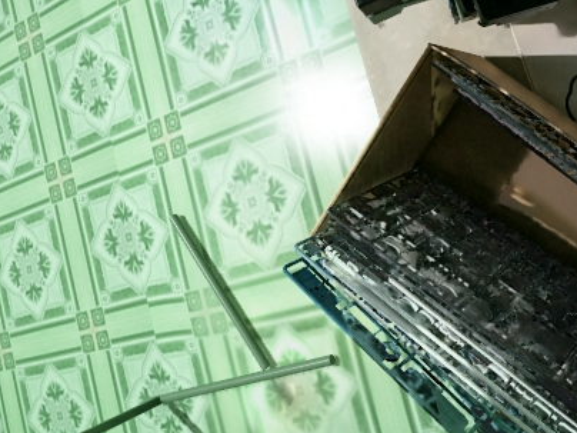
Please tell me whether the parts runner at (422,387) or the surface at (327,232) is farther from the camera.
the surface at (327,232)

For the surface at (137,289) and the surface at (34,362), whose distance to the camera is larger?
the surface at (34,362)

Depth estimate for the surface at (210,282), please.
1.15 m

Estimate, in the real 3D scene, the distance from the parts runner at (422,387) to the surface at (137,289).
0.89 m

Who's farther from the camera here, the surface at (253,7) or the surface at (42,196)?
the surface at (42,196)

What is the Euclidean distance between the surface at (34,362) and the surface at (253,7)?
0.88 m

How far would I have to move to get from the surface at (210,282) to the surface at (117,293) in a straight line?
0.25 m

